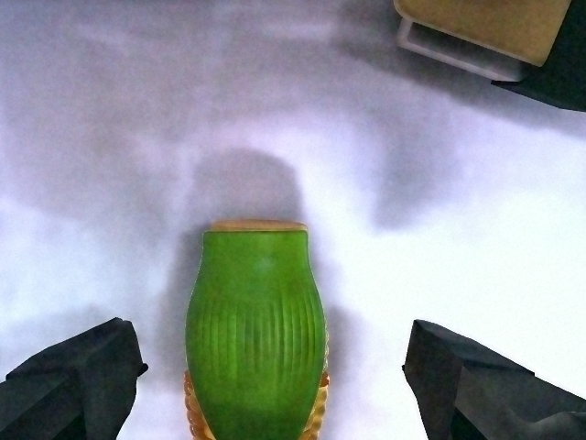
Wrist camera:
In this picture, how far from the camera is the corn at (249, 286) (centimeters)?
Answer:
14.6 centimeters.
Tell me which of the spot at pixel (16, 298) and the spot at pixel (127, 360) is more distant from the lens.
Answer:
The spot at pixel (16, 298).
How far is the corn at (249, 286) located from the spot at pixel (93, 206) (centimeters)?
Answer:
5.8 centimeters.
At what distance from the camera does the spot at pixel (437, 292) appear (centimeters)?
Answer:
18.1 centimeters.
